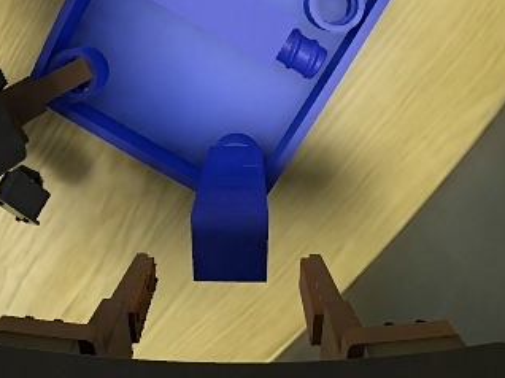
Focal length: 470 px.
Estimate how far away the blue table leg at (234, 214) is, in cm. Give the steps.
Physical size ~ 2.9 cm
Opposite edges: (190, 214), (267, 214)
Size in pixels = 267 - 190 = 77 px
Depth = focal length * physical size / size in pixels = 470 * 2.9 / 77 = 17.7 cm
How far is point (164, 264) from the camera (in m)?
0.32
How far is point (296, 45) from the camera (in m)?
0.25
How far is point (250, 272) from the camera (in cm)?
17.9
